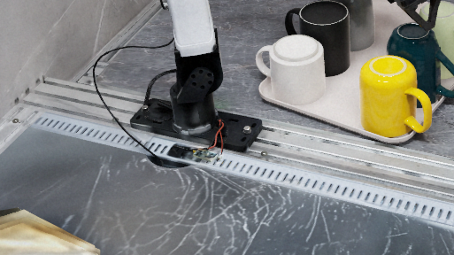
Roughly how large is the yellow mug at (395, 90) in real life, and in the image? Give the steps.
Physical size ≈ 11.7 cm
Edges: (395, 55), (395, 136)
Size in pixels = 136 - 55 = 81 px
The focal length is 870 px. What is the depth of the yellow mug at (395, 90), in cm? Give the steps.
Distance = focal length * physical size / size in pixels = 870 * 11.7 / 81 = 125.7 cm
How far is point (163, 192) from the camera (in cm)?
121.2
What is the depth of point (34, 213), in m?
1.198
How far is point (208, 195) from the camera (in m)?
1.199
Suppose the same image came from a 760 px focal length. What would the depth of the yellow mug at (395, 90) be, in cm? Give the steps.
Distance = focal length * physical size / size in pixels = 760 * 11.7 / 81 = 109.8 cm
